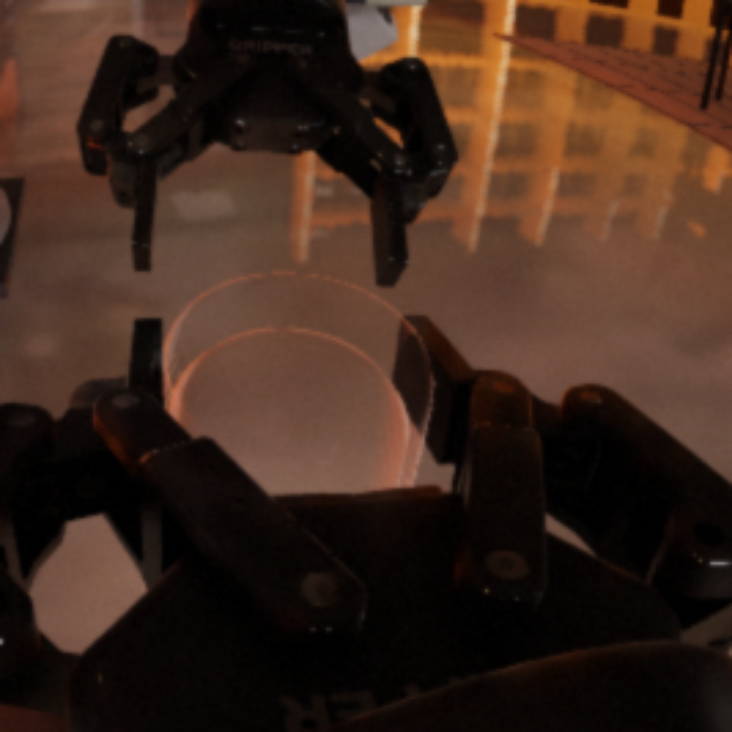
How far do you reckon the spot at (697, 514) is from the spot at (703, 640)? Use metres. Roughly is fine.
0.02 m
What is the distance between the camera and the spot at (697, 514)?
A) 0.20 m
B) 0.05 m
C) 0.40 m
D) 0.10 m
D
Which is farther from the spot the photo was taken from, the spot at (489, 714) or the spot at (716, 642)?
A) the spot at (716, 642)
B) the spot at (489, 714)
A
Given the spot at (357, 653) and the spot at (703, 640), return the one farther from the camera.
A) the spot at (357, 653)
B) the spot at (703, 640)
B
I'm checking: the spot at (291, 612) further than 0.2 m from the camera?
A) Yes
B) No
B
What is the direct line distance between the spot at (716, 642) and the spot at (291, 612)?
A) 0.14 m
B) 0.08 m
B
